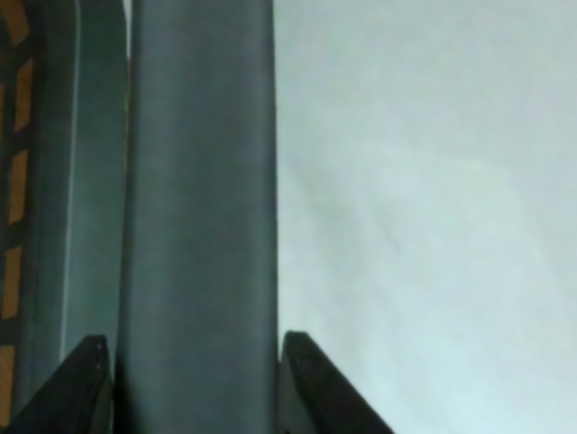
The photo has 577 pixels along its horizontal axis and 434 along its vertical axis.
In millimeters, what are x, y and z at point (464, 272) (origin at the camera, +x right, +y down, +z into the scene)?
(113, 37, 460)

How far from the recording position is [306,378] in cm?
8.4

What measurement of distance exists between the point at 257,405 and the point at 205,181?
0.036 m

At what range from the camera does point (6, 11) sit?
1.608 feet

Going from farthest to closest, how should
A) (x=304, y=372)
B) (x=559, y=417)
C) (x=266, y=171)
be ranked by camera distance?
(x=559, y=417) → (x=266, y=171) → (x=304, y=372)

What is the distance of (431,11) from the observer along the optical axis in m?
0.402

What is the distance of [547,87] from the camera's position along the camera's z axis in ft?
1.261

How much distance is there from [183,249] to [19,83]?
0.439m

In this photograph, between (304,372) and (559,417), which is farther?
(559,417)

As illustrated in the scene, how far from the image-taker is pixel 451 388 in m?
0.507

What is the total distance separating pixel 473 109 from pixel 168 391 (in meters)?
0.349

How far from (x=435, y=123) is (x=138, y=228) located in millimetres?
349

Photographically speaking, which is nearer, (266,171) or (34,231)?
(266,171)

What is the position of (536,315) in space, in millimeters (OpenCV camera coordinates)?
(151, 62, 443)

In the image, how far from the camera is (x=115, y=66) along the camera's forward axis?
0.219 m

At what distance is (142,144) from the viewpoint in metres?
0.107

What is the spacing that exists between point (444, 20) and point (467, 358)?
0.231m

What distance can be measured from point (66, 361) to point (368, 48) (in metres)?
0.376

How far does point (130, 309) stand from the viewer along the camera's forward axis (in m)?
0.100

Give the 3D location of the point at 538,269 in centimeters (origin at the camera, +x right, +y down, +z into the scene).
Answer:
(14.7, 3.2, 43.0)

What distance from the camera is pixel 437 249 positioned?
1.525 ft

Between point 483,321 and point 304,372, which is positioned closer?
point 304,372

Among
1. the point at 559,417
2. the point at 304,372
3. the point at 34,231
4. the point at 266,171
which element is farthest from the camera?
the point at 559,417
